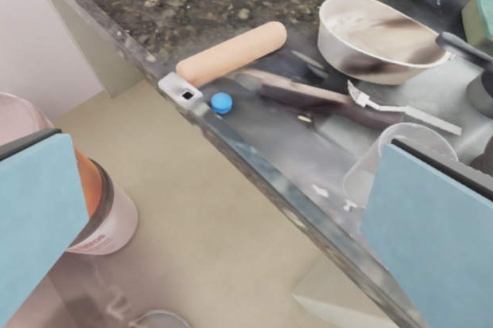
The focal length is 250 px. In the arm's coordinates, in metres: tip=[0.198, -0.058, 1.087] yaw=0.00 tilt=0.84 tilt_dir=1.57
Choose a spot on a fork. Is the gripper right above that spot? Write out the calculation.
Fork: pixel (416, 114)
Going straight down, the gripper lands at: (220, 267)
Gap right in the image ≈ 0.254 m
Gap up in the image ≈ 0.181 m
Image right, in the arm's axes = (cos(yaw), sin(yaw)) = (cos(0.00), sin(0.00)) = (1.000, 0.000)
Image up, in the arm's axes = (-sin(yaw), cos(yaw)) = (0.000, 1.000)
Move = gap right * image right + gap up * image up = 0.254 * (1.000, 0.000) + 0.181 * (0.000, 1.000) = (0.254, 0.181) m
Goal = tip + move = (0.198, -0.058) + (0.254, 0.181) = (0.452, 0.123) m
Length of the move = sqrt(0.254^2 + 0.181^2) = 0.312 m
Lined up (within 0.02 m)? 0.312 >= 0.02, so no
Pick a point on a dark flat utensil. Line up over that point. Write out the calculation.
Dark flat utensil: pixel (359, 113)
Going straight down, the gripper lands at: (220, 267)
Gap right in the image ≈ 0.179 m
Gap up in the image ≈ 0.180 m
Image right, in the arm's axes = (cos(yaw), sin(yaw)) = (cos(0.00), sin(0.00)) = (1.000, 0.000)
Image up, in the arm's axes = (-sin(yaw), cos(yaw)) = (0.000, 1.000)
Move = gap right * image right + gap up * image up = 0.179 * (1.000, 0.000) + 0.180 * (0.000, 1.000) = (0.179, 0.180) m
Goal = tip + move = (0.198, -0.058) + (0.179, 0.180) = (0.377, 0.122) m
Length of the move = sqrt(0.179^2 + 0.180^2) = 0.254 m
Lined up before the move (within 0.02 m)? 0.254 >= 0.02, so no
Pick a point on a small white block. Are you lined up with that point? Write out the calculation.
Small white block: pixel (174, 80)
Going straight down, the gripper lands at: (220, 267)
Gap right in the image ≈ -0.073 m
Gap up in the image ≈ 0.218 m
Image right, in the arm's axes = (cos(yaw), sin(yaw)) = (cos(0.00), sin(0.00)) = (1.000, 0.000)
Image up, in the arm's axes = (-sin(yaw), cos(yaw)) = (0.000, 1.000)
Move = gap right * image right + gap up * image up = -0.073 * (1.000, 0.000) + 0.218 * (0.000, 1.000) = (-0.073, 0.218) m
Goal = tip + move = (0.198, -0.058) + (-0.073, 0.218) = (0.125, 0.160) m
Length of the move = sqrt((-0.073)^2 + 0.218^2) = 0.230 m
Lined up (within 0.02 m)? 0.230 >= 0.02, so no
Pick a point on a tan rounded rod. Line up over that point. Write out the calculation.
Tan rounded rod: pixel (274, 33)
Going straight down, the gripper lands at: (220, 267)
Gap right in the image ≈ 0.067 m
Gap up in the image ≈ 0.309 m
Image right, in the arm's axes = (cos(yaw), sin(yaw)) = (cos(0.00), sin(0.00)) = (1.000, 0.000)
Image up, in the arm's axes = (-sin(yaw), cos(yaw)) = (0.000, 1.000)
Move = gap right * image right + gap up * image up = 0.067 * (1.000, 0.000) + 0.309 * (0.000, 1.000) = (0.067, 0.309) m
Goal = tip + move = (0.198, -0.058) + (0.067, 0.309) = (0.265, 0.251) m
Length of the move = sqrt(0.067^2 + 0.309^2) = 0.316 m
Lined up before the move (within 0.02 m)? 0.316 >= 0.02, so no
